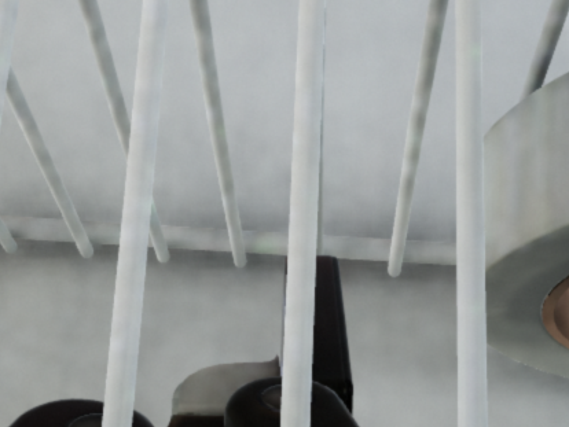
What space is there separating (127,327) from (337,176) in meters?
0.142

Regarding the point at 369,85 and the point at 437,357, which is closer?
the point at 437,357

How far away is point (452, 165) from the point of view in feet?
0.776

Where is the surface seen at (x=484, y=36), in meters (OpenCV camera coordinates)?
(0.039, -0.034, 0.248)

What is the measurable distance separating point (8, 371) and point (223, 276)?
41 millimetres

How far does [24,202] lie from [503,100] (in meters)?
0.092

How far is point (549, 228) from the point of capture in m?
0.139

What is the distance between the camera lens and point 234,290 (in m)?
0.226

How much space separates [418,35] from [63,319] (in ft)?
0.287

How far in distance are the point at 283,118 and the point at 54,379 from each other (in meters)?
0.065

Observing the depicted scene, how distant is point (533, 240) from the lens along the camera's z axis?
5.57 inches

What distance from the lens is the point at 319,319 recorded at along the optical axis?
147 mm

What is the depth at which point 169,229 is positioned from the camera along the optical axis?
220 mm

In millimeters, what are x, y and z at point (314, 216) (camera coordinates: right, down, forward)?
(2, 0, 100)

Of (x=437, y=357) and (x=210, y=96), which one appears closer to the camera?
(x=210, y=96)

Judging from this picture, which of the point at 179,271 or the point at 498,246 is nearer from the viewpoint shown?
the point at 498,246

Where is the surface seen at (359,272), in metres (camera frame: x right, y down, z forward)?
(0.013, 0.011, 0.228)

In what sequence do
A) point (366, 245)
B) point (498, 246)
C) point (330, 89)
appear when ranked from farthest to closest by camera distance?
1. point (330, 89)
2. point (366, 245)
3. point (498, 246)

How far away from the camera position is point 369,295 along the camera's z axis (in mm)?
226

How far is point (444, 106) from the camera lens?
241 mm

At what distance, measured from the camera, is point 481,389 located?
94 mm

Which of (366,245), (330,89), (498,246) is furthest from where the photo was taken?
(330,89)

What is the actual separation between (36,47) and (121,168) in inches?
1.23
